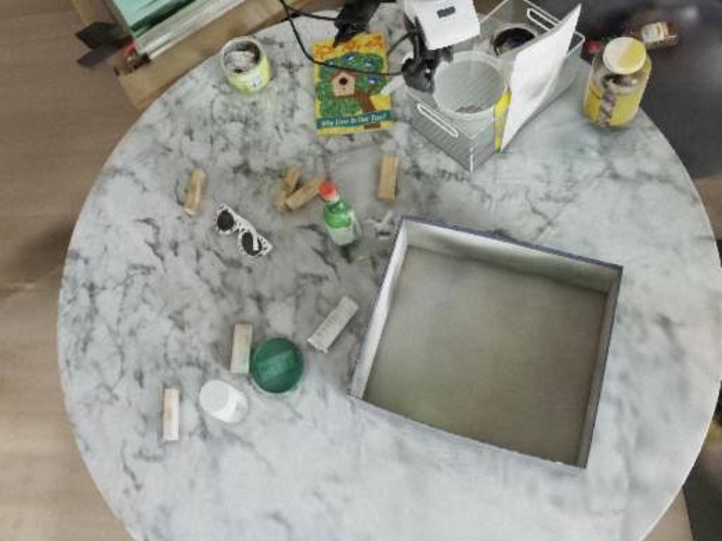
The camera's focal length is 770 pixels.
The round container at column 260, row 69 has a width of 0.08 m.
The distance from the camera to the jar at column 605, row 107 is 1.18 m.
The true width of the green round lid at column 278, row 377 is 0.09 m.
